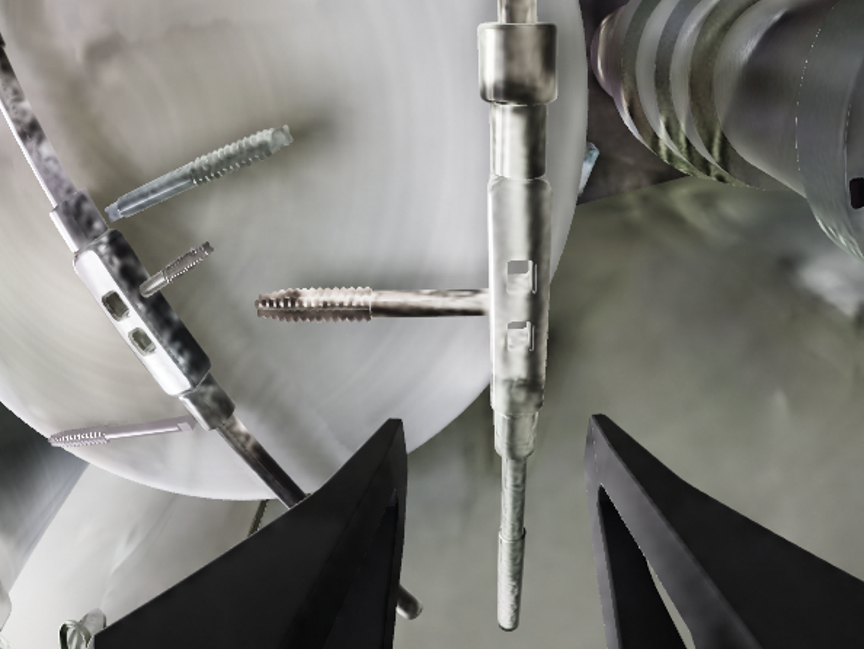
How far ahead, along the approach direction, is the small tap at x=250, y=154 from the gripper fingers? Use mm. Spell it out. seventeen millimetres
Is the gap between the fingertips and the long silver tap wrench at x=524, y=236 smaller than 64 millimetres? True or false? true
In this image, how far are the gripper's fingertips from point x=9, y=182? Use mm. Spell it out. one hundred forty-one millimetres
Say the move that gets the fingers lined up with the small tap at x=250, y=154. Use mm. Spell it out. forty-nine millimetres left, then fifty-six millimetres up
